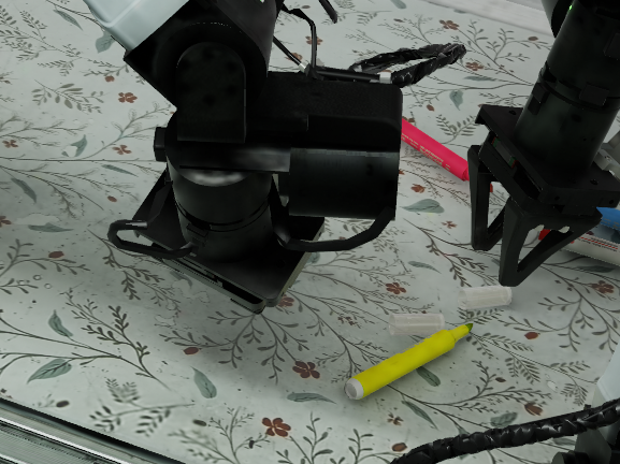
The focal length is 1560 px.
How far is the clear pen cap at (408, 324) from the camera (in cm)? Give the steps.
Physical size ~ 3.9 cm
Edges: (387, 324), (444, 324)
Size in pixels = 444 - 387 = 57 px
Distance = focal length * physical size / size in pixels = 1560 * 3.9 / 57 = 106.7 cm
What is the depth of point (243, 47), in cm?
77.8
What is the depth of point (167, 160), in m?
0.853
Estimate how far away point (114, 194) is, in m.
1.176
